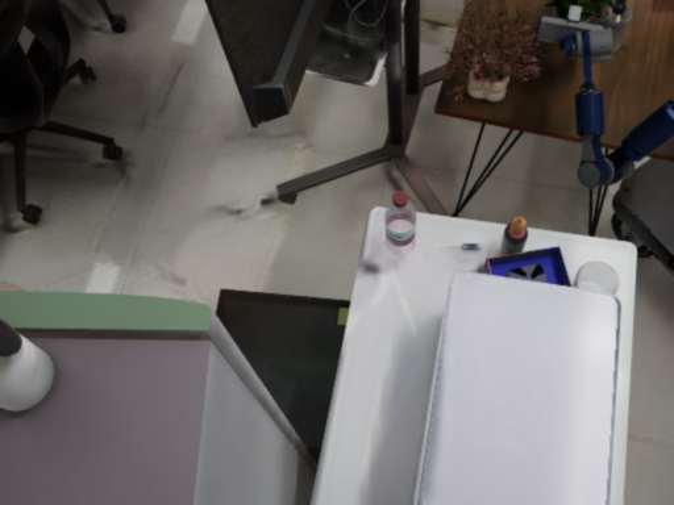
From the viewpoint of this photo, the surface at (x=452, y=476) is 1.35 m away.
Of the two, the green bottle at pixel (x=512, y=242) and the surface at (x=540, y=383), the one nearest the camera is the surface at (x=540, y=383).
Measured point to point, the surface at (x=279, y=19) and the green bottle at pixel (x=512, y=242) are 0.68 m apart.
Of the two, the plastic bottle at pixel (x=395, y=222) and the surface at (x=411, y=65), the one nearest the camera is the plastic bottle at pixel (x=395, y=222).
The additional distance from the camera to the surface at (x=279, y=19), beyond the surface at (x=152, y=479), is 0.64 m.
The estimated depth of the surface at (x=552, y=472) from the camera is 1.34 m.
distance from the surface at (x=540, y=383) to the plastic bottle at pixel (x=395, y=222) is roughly 0.46 m
